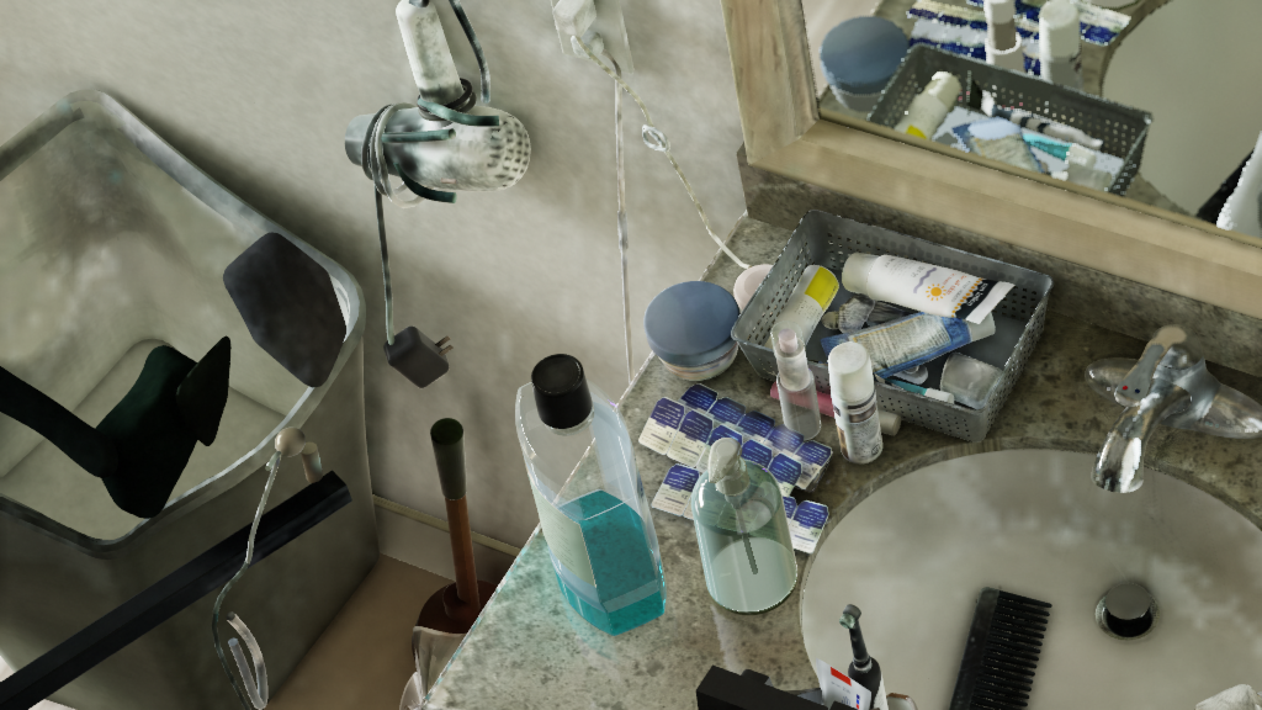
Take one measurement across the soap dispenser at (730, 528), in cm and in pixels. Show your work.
True size ≈ 7.2 cm
Endpoints: (696, 535), (786, 517)
Size in the image = √((786 − 696)² + (535 − 517)²) = 92 px
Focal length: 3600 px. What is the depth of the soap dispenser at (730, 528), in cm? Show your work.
Distance from the camera = focal length × true size ÷ size in the image = 3600 × 7.2 ÷ 92 = 281.7 cm
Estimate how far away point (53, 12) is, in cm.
349.0
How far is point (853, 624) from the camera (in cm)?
256.5
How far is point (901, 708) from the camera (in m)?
2.69
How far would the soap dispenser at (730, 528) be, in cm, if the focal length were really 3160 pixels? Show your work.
Distance from the camera = focal length × true size ÷ size in the image = 3160 × 7.2 ÷ 92 = 247.3 cm
